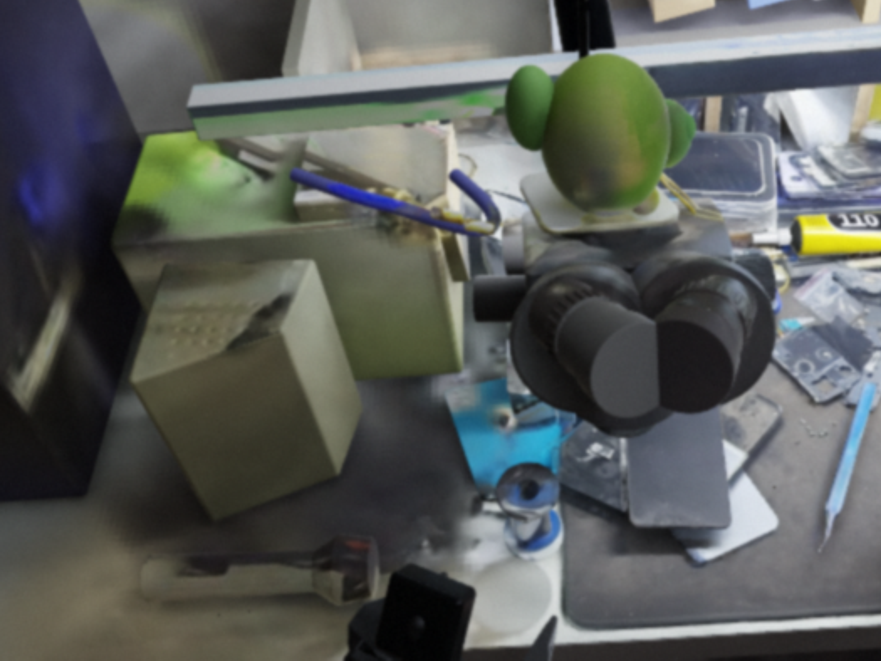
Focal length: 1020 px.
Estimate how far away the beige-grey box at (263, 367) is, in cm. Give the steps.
Real span ~ 15.0 cm
Endpoints: (144, 407), (341, 342)
Apparent span = sqrt((341 - 144)**2 + (407 - 342)**2) = 207 px
Depth = focal length * real span / apparent span = 1020 * 15.0 / 207 = 73.9 cm
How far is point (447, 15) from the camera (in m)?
1.014
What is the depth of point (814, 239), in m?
0.861
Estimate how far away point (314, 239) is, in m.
0.725
